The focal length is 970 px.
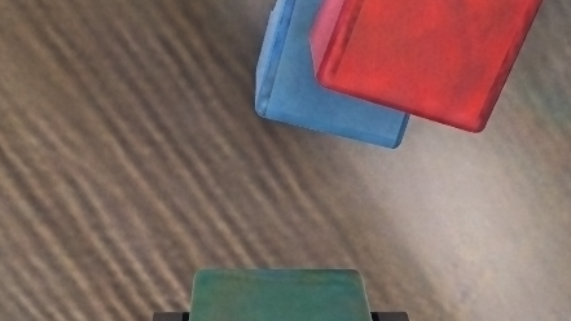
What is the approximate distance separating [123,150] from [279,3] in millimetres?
57

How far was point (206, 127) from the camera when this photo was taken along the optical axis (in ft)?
0.738

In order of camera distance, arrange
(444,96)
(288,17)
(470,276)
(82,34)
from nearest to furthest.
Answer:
(444,96)
(288,17)
(82,34)
(470,276)

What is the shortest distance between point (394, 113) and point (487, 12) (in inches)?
1.63

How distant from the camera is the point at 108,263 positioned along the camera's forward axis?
0.237 metres

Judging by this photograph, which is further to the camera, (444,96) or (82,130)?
(82,130)

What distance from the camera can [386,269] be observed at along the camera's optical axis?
0.785ft

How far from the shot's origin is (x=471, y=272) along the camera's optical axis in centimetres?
24.0

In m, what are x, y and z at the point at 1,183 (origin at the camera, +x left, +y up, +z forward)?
(0.067, -0.005, 0.229)

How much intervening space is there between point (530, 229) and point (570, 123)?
28 mm

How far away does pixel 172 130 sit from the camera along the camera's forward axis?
22.5 centimetres

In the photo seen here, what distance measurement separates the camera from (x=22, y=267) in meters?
0.237

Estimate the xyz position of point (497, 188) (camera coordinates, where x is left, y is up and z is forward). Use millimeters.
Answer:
(-50, -7, 232)

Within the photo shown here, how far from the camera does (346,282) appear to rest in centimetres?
17.0

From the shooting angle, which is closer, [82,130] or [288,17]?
[288,17]

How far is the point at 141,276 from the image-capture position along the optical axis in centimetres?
23.9

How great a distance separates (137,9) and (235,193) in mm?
49

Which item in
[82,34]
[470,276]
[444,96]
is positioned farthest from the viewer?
[470,276]

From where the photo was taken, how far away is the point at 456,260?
0.784 feet

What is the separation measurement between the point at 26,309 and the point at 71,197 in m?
0.034

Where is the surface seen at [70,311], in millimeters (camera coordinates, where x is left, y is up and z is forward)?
(54, -38, 242)

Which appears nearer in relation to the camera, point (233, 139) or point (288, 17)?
point (288, 17)

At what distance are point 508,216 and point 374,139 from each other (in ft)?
0.188
